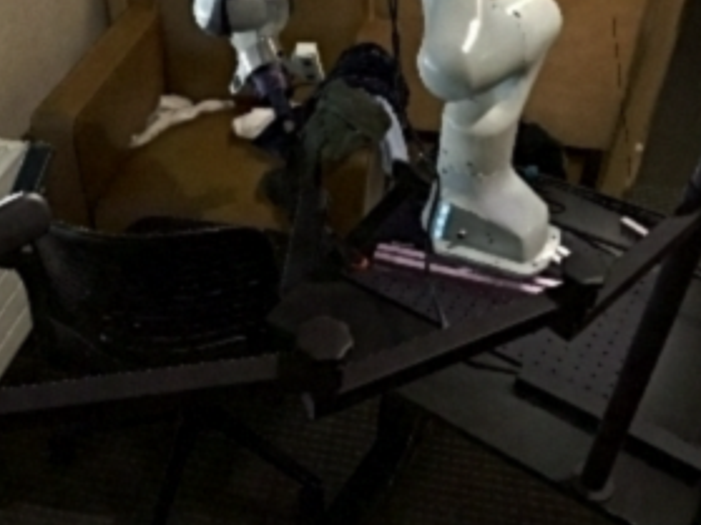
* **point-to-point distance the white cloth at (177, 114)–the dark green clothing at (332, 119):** 0.66 m
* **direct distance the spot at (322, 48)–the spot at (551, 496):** 1.25 m
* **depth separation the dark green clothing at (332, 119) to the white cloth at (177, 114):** 0.47 m
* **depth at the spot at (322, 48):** 2.09 m
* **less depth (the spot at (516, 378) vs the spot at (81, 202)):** the spot at (516, 378)
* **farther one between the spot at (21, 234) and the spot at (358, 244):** the spot at (358, 244)
